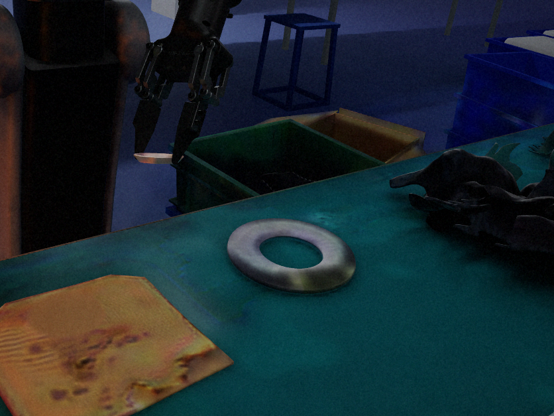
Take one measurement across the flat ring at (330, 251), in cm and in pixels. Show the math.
Physical size: about 13.2 cm
Edges: (227, 244), (355, 268)
Size in pixels = sqrt((355 - 227)^2 + (268 - 244)^2) = 130 px
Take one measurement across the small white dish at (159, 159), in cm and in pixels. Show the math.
Physical size: about 3.5 cm
Edges: (136, 158), (171, 158)
Size in pixels = 171 - 136 = 35 px
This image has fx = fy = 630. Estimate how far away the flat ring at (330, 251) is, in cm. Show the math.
Depth = focal length * physical size / size in pixels = 630 * 13.2 / 130 = 64.0 cm
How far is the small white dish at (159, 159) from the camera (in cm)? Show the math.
Depth = focal length * physical size / size in pixels = 630 * 3.5 / 35 = 63.0 cm
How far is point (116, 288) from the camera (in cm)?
57.8
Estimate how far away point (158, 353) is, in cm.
50.5
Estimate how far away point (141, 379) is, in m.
0.478
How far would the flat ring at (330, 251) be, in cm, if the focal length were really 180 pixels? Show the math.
Depth = focal length * physical size / size in pixels = 180 * 13.2 / 130 = 18.3 cm
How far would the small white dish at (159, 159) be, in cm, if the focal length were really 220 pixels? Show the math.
Depth = focal length * physical size / size in pixels = 220 * 3.5 / 35 = 22.0 cm
